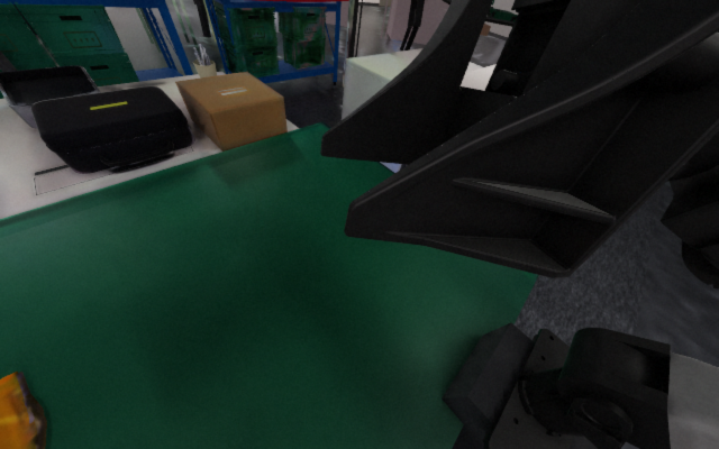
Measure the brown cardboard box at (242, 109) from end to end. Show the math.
True span ≈ 28.6 cm
Opposite edges: (191, 117), (284, 104)
Span in the image = sqrt((284 - 191)^2 + (117 - 104)^2) = 94 px
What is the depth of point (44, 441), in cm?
26.7
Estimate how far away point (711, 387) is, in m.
0.168
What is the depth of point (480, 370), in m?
0.315
